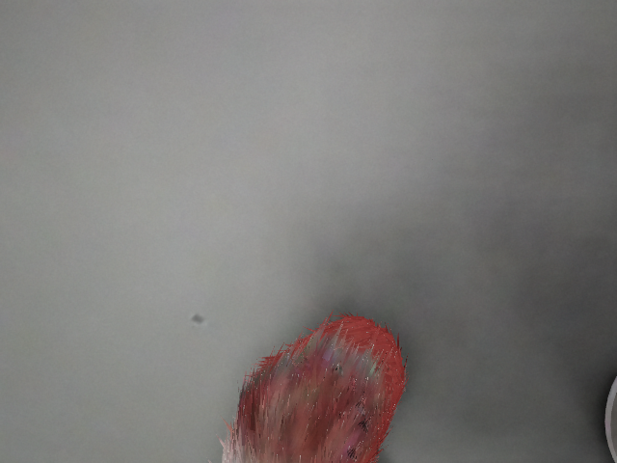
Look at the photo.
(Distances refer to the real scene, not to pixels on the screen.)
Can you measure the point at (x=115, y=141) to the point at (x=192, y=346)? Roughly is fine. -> 9 centimetres
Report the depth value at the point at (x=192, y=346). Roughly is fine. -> 21 centimetres
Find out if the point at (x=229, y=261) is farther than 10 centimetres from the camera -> yep
